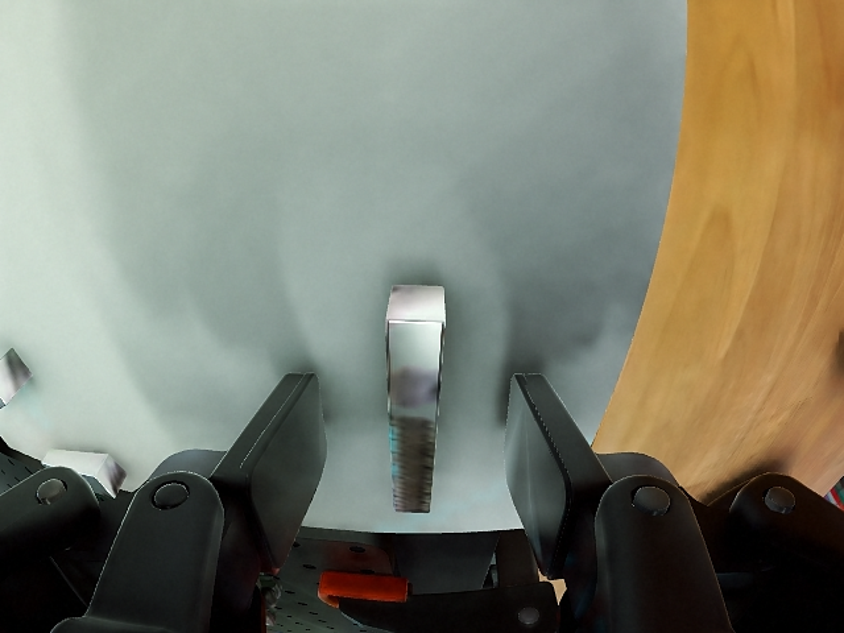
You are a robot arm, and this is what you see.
[request] Is 4 inches more than the distance from the fingertips to the surface at (236, 433)? (Y/N)
[reply] Y
[request] So if I just push forward from here, do I pass within 2 inches of the surface at (691, 140)? (Y/N)
[reply] N
[request] tool tip to the surface at (694, 78), distance please
In inches, please. A rough figure will do. Tell me briefly.
[reply] 6 inches in a straight line.
[request] Along the gripper's pointing direction, would the surface at (691, 140) lie beyond a 3 inches advance? (Y/N)
[reply] N
